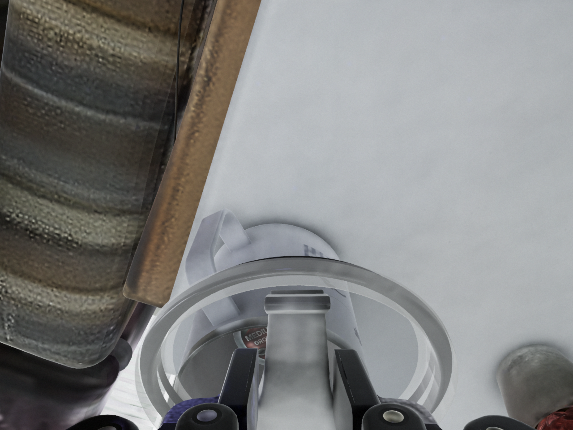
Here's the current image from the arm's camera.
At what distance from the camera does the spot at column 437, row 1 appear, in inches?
Approximately 8.6 inches
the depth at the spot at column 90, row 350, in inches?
Approximately 14.5 inches
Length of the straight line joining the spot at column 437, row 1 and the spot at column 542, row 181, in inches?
Approximately 4.8 inches
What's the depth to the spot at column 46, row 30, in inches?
Approximately 10.8 inches
